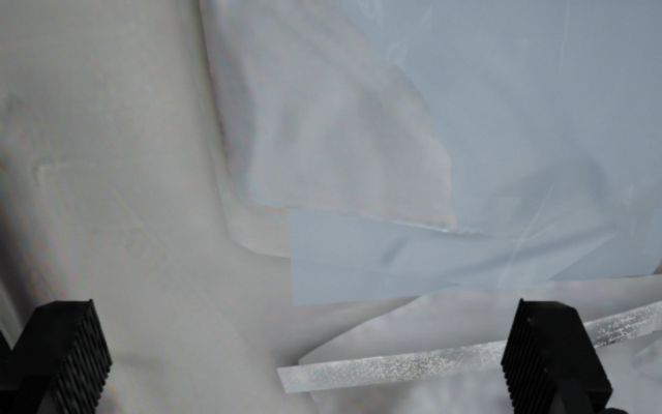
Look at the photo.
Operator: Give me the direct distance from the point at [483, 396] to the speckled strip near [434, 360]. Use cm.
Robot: ~3.4 centimeters
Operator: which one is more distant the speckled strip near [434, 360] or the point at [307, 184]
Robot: the speckled strip near [434, 360]
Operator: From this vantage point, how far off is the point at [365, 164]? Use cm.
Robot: ~20.9 centimeters
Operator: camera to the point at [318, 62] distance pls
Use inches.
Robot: ~7.5 inches
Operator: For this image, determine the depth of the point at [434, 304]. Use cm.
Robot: ~24.5 centimeters
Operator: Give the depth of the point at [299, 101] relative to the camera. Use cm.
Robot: ~19.8 centimeters
